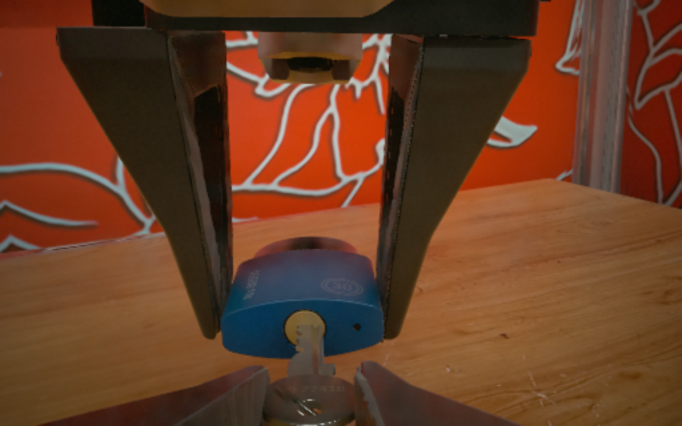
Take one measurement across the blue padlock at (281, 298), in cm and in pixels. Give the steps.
True span ≈ 3.6 cm
Edge pixels: (226, 302), (378, 292)
Span in pixels = √((378 − 226)² + (302 − 292)²) = 152 px
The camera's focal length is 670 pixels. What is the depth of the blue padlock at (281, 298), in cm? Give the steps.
Distance = focal length × true span ÷ span in pixels = 670 × 3.6 ÷ 152 = 15.9 cm
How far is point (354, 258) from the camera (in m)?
0.180
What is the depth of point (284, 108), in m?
0.582
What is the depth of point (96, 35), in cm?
11.7
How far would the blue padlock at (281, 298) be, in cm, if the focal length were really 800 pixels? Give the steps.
Distance = focal length × true span ÷ span in pixels = 800 × 3.6 ÷ 152 = 18.9 cm
